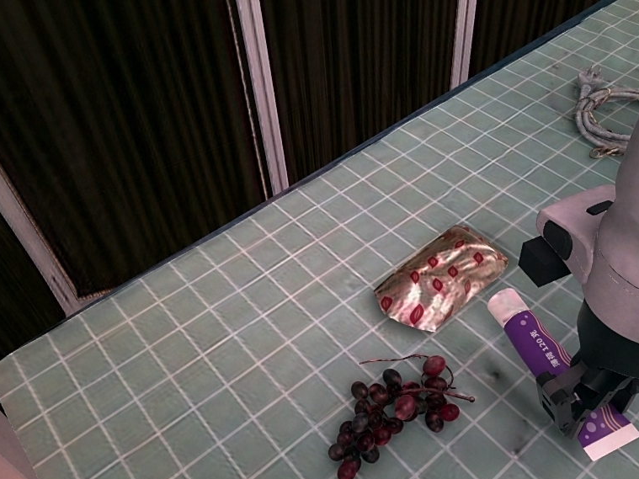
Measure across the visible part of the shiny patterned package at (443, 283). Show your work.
Actual size ≈ 8.2 cm
Opposite edges: (416, 252), (463, 306)
Size in pixels = √((463 − 416)² + (306 − 252)²) = 72 px
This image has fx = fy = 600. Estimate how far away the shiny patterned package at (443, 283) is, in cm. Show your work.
Distance = focal length × actual size ÷ size in pixels = 600 × 8.2 ÷ 72 = 68.3 cm
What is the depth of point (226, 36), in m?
1.04
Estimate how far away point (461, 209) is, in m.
0.78
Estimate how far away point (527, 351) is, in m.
0.55
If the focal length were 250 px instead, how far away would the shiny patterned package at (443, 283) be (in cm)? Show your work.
Distance = focal length × actual size ÷ size in pixels = 250 × 8.2 ÷ 72 = 28.5 cm
